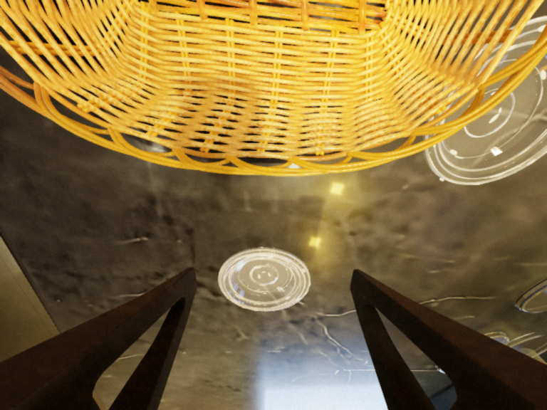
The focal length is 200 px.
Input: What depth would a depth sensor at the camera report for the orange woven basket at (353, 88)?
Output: 11.8 centimetres or so.
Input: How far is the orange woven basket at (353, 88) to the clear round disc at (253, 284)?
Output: I'd say 19.4 centimetres.
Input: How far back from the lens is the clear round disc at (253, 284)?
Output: About 21.1 centimetres from the camera.
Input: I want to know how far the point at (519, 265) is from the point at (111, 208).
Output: roughly 39.9 centimetres
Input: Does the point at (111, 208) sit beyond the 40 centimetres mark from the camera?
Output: No
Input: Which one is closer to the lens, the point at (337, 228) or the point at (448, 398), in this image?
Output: I'd say the point at (337, 228).
